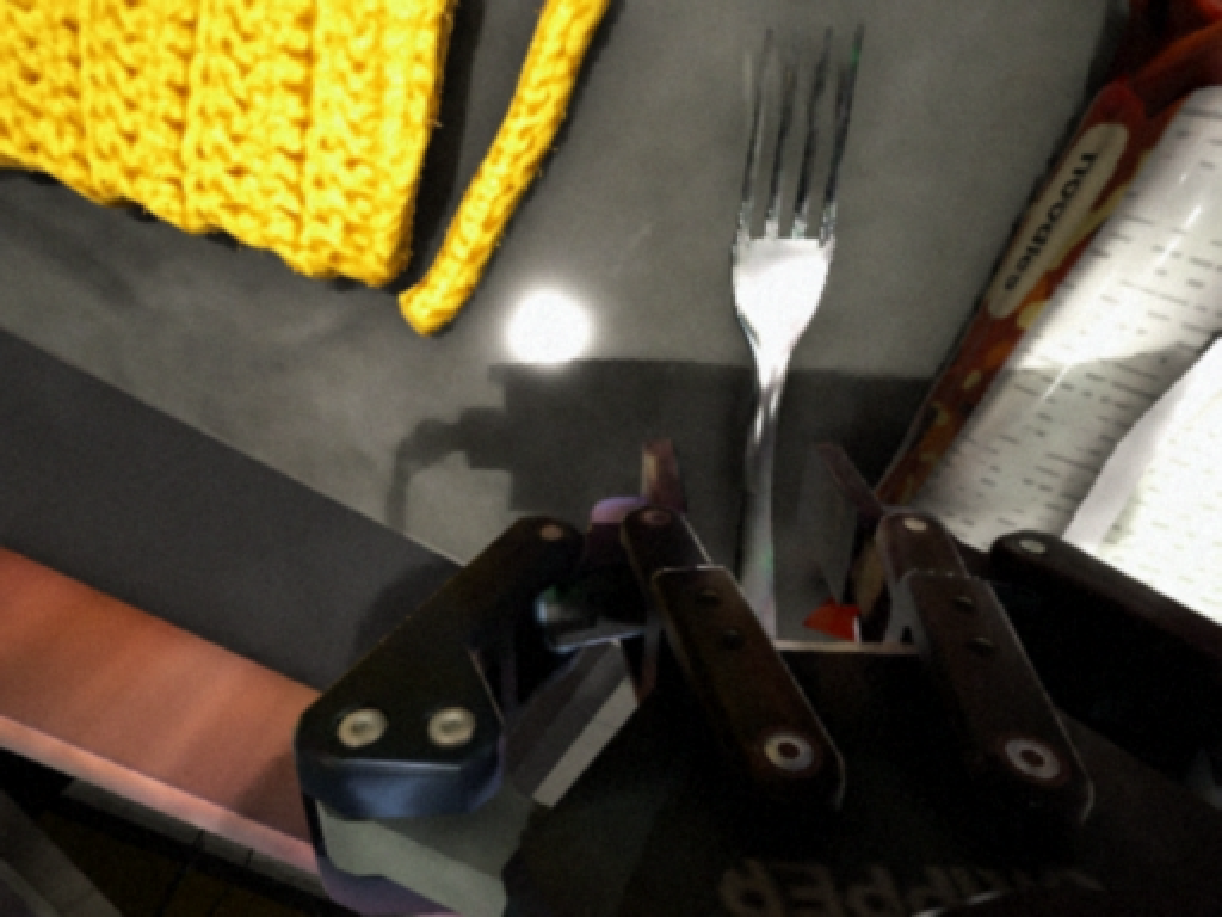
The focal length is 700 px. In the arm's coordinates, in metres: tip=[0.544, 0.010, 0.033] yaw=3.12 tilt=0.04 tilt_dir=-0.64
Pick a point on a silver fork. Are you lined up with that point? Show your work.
Silver fork: at (774, 275)
Spot straight below the gripper: (723, 434)
Gap right in the image ≈ 0.008 m
Gap up in the image ≈ 0.044 m
Image right, in the arm's axes = (cos(yaw), sin(yaw)) = (cos(3.12), sin(3.12)) = (-1.000, 0.022)
Image up, in the arm's axes = (-sin(yaw), cos(yaw)) = (-0.022, -1.000)
Move = gap right × image right + gap up × image up = 0.008 × (-1.000, 0.022) + 0.044 × (-0.022, -1.000) = (-0.009, -0.044) m
Target = tip + move = (0.544, 0.010) + (-0.009, -0.044) = (0.535, -0.034) m
Distance to move = √((-0.009)² + (-0.044)²) = 0.045 m
Lined up (within 0.02 m)? 0.045 ≥ 0.02, so no
